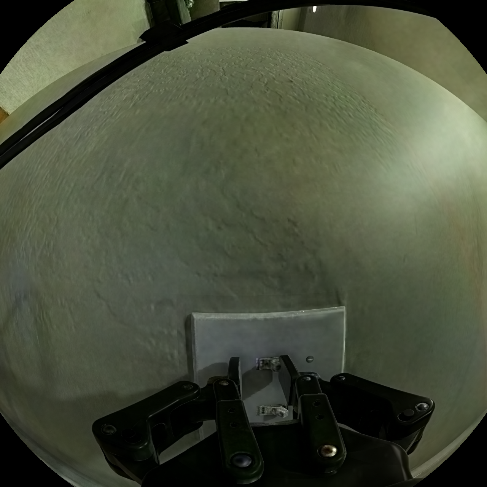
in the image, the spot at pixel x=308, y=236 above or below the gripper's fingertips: above
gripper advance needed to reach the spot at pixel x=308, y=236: 0.02 m
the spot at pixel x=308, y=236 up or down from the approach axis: up
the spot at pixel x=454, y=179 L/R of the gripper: right
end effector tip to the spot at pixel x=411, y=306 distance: 0.16 m
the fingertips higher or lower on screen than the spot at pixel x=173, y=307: lower
